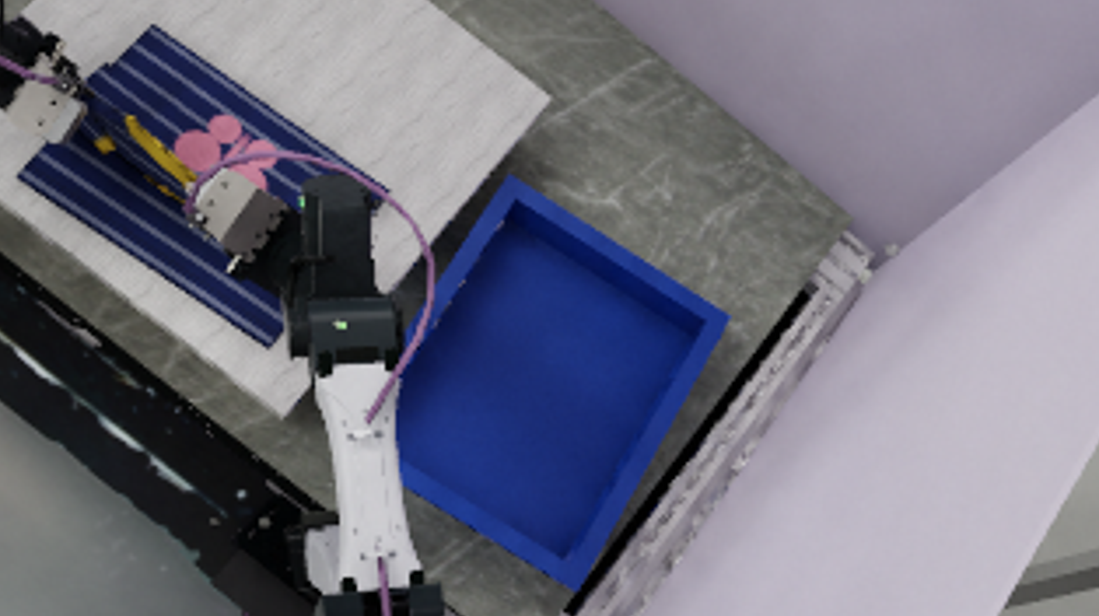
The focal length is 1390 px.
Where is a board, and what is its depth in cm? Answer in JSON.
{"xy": [421, 141], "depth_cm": 151.7}
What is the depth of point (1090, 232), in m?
1.05
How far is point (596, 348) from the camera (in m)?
1.61
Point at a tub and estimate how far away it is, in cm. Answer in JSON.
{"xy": [481, 439], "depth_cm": 155.0}
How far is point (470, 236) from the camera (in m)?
1.54
